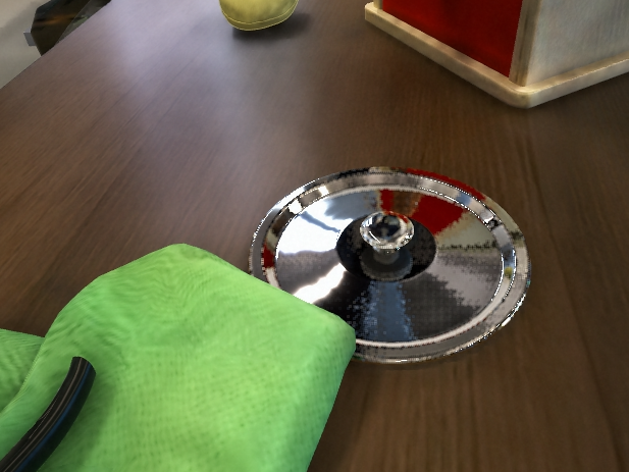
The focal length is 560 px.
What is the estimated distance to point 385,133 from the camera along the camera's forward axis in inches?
10.37

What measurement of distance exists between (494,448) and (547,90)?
0.19m

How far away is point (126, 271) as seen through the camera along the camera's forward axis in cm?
16.3

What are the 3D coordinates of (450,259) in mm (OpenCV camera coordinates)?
(47, 8, 194)

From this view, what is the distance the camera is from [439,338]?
16.9 cm

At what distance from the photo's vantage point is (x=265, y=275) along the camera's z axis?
193 millimetres

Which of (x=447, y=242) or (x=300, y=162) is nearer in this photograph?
(x=447, y=242)

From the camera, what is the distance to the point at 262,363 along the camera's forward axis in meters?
0.14

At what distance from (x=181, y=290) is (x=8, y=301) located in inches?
3.15

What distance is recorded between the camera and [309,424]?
5.27 inches

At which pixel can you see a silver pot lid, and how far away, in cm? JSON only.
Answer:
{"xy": [417, 267], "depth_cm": 19.1}

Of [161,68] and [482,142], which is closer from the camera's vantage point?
[482,142]

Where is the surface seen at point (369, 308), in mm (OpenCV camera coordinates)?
(18, 23, 181)

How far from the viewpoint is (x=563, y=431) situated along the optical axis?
0.486 feet

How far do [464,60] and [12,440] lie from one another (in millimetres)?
263

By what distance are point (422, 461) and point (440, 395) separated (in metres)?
0.02

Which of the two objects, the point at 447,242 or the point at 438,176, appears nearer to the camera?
the point at 447,242

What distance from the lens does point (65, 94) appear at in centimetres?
31.2
